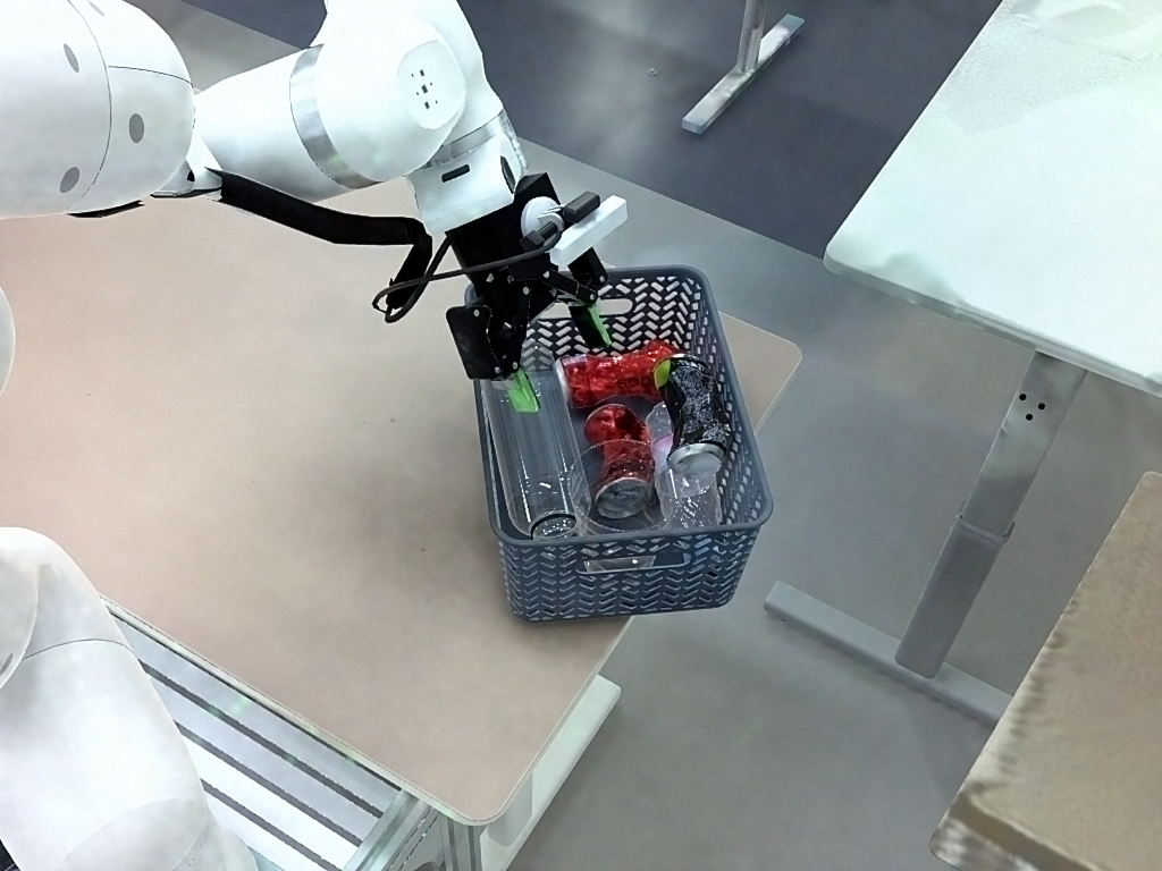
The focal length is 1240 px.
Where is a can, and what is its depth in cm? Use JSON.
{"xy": [695, 388], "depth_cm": 109.3}
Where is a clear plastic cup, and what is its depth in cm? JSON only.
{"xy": [603, 495], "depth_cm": 107.2}
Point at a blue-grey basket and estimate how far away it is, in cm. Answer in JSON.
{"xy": [541, 592], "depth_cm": 101.7}
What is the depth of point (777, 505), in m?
2.230
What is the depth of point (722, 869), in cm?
180.0
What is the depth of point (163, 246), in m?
1.347
